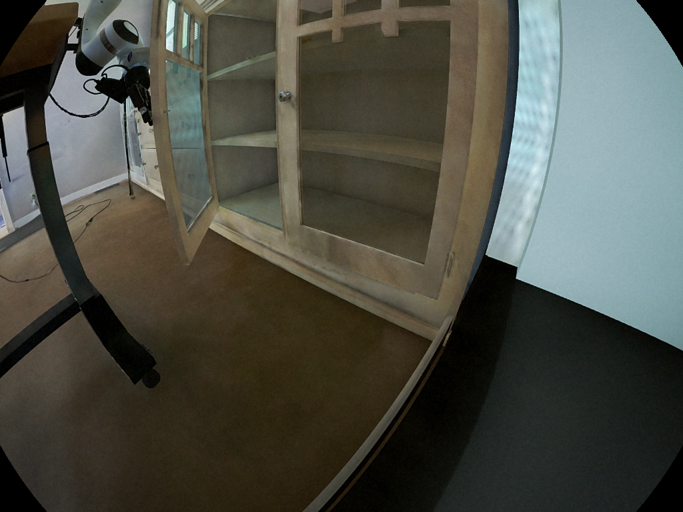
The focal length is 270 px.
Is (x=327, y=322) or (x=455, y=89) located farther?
(x=327, y=322)

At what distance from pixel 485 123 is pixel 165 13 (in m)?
0.792

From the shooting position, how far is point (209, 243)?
1.053 meters

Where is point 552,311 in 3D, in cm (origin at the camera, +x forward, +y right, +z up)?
(69.6, 70.8, -18.7)

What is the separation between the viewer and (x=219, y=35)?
78.8 centimetres

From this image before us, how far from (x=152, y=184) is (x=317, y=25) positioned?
1.970m

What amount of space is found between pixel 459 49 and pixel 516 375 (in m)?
0.708

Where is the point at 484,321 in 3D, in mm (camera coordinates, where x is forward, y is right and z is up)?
(684, 411, -187)

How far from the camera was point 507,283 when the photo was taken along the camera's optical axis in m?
0.842

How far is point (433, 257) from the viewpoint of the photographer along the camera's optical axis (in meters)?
0.560

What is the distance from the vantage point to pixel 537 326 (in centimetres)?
64.7

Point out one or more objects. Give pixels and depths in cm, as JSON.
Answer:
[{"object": "glass cabinet door", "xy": [169, 84], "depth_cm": 53.2}]

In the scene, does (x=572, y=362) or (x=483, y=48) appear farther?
(x=572, y=362)

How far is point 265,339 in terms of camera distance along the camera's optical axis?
2.065ft

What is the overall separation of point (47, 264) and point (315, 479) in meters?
1.712

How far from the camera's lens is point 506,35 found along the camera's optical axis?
0.279 meters

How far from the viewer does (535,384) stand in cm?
47.9

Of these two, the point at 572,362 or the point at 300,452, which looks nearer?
the point at 300,452
